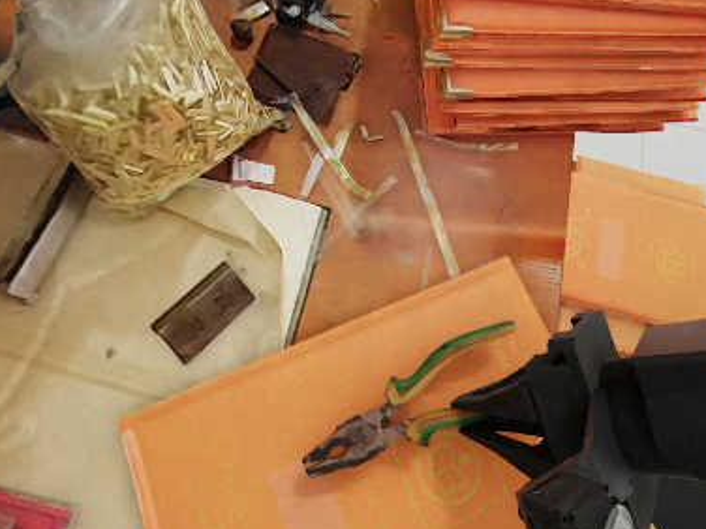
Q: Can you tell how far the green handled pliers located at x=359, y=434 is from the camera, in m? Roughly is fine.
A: 0.26 meters
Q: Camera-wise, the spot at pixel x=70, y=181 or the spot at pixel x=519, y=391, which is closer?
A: The spot at pixel x=519, y=391
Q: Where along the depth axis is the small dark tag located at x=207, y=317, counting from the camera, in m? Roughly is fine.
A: 0.34 meters
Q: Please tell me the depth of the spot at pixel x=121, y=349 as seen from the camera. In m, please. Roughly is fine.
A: 0.33 meters
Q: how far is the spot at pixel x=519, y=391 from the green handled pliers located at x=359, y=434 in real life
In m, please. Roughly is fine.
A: 0.11 meters
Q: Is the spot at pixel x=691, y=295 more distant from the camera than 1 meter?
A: No
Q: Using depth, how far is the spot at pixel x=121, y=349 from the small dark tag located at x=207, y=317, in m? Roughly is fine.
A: 0.07 meters
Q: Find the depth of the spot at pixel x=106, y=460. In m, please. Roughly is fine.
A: 0.31 meters
